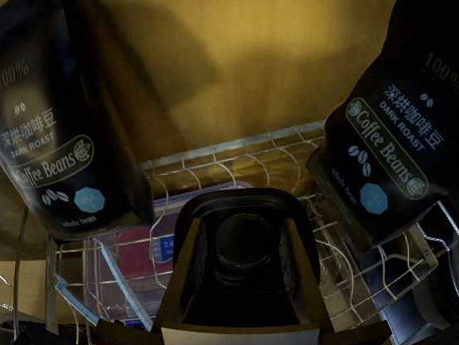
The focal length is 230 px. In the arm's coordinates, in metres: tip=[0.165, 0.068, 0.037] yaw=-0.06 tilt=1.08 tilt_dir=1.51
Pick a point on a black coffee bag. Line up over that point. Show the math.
Black coffee bag: at (24, 63)
Going straight down, the gripper lands at: (243, 252)
Gap right in the image ≈ -0.153 m
Gap up in the image ≈ 0.063 m
Image right, in the arm's axes = (cos(yaw), sin(yaw)) = (cos(-0.06), sin(-0.06)) = (0.998, -0.060)
Image up, in the arm's axes = (-sin(yaw), cos(yaw)) = (0.060, 0.998)
Move = gap right × image right + gap up × image up = -0.153 × (0.998, -0.060) + 0.063 × (0.060, 0.998) = (-0.149, 0.072) m
New position = tip + move = (0.165, 0.068) + (-0.149, 0.072) = (0.016, 0.140) m
Distance to move = √((-0.149)² + 0.072²) = 0.165 m
Lined up to begin with (within 0.02 m)? 0.165 ≥ 0.02, so no
